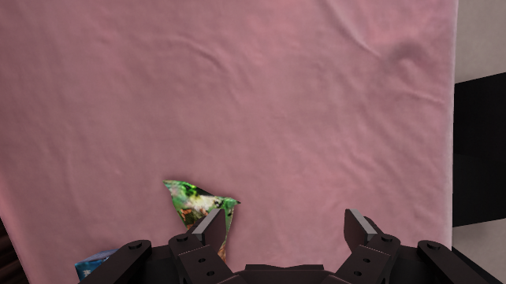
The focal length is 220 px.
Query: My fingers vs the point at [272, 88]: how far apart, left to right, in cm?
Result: left: 1.9cm
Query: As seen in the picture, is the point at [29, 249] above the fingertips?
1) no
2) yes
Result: 1
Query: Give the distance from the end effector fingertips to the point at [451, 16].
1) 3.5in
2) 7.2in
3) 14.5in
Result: 3
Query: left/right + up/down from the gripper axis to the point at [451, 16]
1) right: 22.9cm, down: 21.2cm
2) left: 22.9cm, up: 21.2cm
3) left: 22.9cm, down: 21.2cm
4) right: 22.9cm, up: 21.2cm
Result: 4
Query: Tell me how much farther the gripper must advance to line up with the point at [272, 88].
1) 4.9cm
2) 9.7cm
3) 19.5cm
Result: 3
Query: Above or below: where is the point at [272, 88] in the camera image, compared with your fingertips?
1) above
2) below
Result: 1
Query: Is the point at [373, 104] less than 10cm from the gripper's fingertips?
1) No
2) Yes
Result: 1
